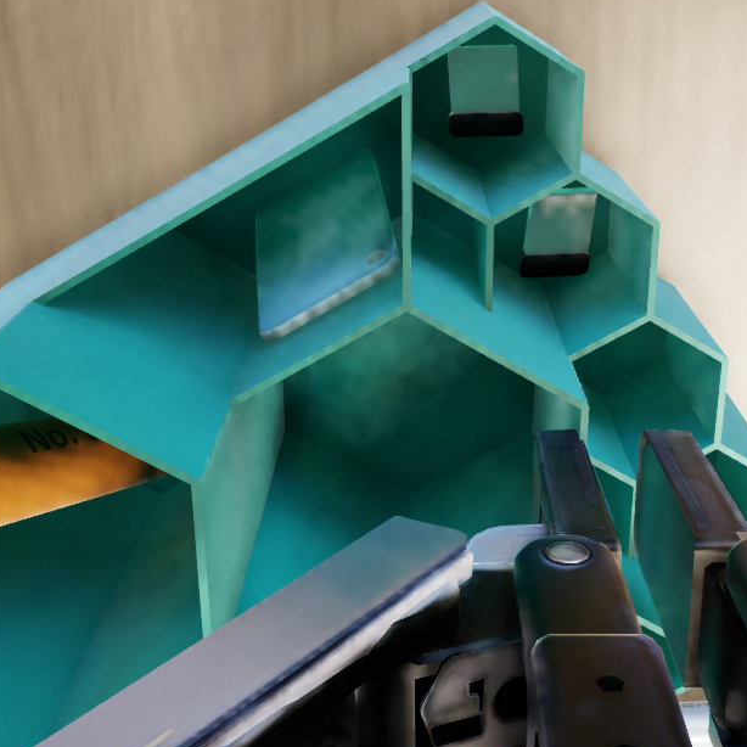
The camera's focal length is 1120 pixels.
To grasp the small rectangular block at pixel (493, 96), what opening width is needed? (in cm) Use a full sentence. Width-wise, the small rectangular block at pixel (493, 96) comes in at 1.2 cm.
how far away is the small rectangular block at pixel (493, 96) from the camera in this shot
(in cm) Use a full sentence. From where the picture was taken, the small rectangular block at pixel (493, 96) is about 19.7 cm away.
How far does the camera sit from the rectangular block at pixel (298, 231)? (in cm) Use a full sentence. The range from the camera to the rectangular block at pixel (298, 231) is 19.2 cm.
